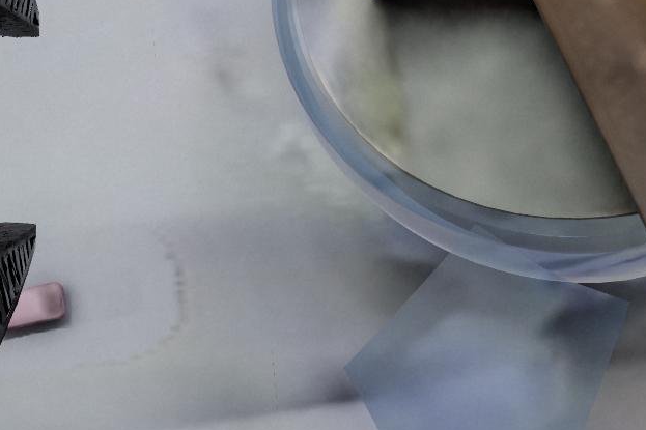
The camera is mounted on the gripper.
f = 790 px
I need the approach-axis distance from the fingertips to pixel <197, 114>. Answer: around 2.1 in
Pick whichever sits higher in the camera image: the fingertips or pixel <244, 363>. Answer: the fingertips
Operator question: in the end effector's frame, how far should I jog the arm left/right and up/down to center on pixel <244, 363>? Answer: 1.8 in to the right, 2.7 in down
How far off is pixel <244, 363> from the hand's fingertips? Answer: around 3.7 in
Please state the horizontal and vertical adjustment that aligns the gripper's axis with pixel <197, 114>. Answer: 1.2 in to the right, 0.2 in up
